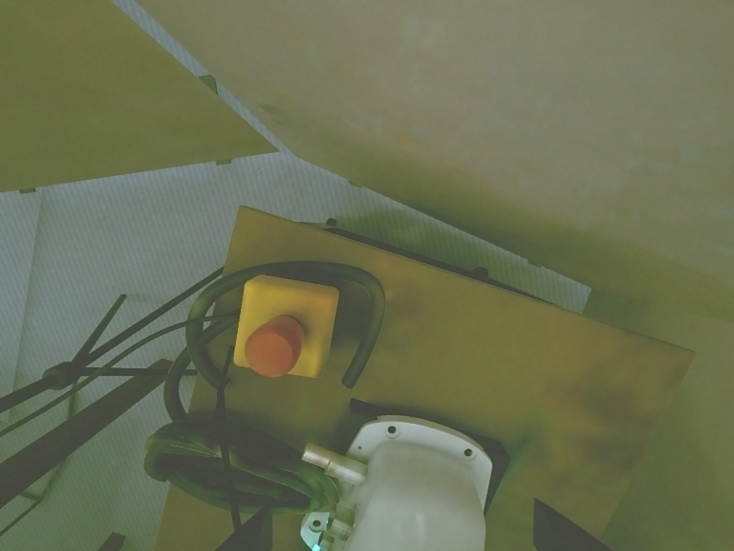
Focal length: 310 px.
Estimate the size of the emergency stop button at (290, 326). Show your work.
True size ≈ 7.4 cm
Endpoints: (239, 319), (332, 333)
Apparent size = sqrt((332 - 239)^2 + (333 - 319)^2) = 94 px
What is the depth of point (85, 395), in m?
0.95
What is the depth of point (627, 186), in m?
0.21
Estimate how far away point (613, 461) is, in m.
0.34
